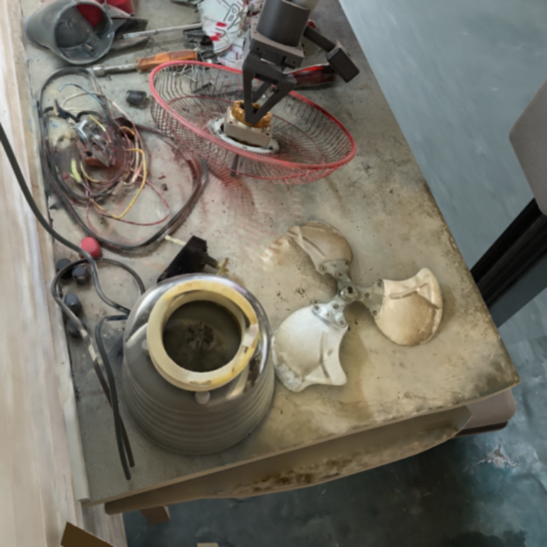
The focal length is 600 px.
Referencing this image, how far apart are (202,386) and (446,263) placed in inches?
17.22

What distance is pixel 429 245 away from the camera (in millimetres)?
828

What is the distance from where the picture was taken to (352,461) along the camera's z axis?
0.715 metres

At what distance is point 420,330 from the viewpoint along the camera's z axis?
0.761 metres

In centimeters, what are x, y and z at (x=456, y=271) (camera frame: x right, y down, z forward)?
(24.8, -0.2, 81.3)

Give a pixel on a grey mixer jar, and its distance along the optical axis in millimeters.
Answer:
[185, 406], 557 millimeters

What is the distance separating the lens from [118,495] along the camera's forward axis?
0.644 metres

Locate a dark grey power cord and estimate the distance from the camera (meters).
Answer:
[119,431], 0.587 meters

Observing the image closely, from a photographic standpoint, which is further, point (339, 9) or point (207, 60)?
point (339, 9)

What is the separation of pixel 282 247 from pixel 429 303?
0.205m

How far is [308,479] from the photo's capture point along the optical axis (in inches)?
27.61

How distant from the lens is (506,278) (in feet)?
3.906

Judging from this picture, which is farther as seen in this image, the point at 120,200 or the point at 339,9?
the point at 339,9

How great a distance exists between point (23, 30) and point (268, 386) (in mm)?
682

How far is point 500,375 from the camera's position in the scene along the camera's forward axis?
751mm

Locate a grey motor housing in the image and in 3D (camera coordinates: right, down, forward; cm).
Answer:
[57,30], at (-32.5, -36.6, 90.2)

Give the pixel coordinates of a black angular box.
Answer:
(187, 259)

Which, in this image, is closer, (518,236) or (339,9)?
(339,9)

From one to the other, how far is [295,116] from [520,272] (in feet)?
1.861

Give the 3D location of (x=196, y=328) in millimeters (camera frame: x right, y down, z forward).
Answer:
(-72, 51, 559)

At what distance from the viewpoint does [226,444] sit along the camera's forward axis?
2.188 feet

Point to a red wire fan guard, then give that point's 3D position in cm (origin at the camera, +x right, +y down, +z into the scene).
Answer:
[240,150], at (-3.7, -13.8, 67.1)
